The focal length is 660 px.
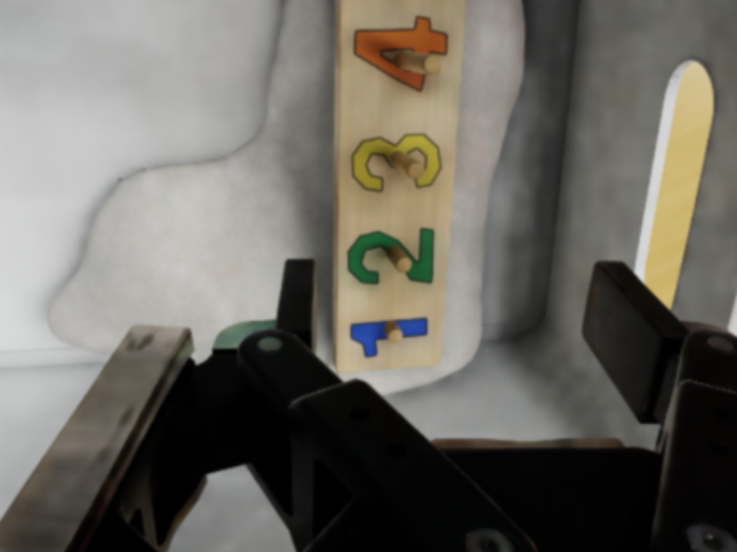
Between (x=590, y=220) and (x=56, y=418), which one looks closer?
(x=590, y=220)

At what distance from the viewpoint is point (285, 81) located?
0.315 m

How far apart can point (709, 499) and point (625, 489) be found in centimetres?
1.2

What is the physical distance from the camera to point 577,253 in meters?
0.345

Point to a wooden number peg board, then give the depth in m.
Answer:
(383, 224), 0.301 m

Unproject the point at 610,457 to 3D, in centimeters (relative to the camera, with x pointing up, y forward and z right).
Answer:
(-2.7, 9.7, 3.6)

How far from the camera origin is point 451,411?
0.354 meters

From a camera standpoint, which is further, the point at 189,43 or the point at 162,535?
the point at 189,43

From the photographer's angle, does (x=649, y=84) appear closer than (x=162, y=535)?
No

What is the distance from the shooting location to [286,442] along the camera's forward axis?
0.122m

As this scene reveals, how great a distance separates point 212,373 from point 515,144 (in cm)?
26.4

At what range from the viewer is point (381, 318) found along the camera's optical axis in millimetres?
318

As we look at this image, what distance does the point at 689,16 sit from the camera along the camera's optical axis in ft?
0.746

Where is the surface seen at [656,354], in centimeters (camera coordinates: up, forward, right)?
(-1.6, 13.3, 5.8)

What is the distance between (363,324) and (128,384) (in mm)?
219

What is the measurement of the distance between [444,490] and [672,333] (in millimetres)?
74

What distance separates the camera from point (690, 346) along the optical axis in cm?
12.1

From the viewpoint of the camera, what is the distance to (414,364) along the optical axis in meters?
0.331
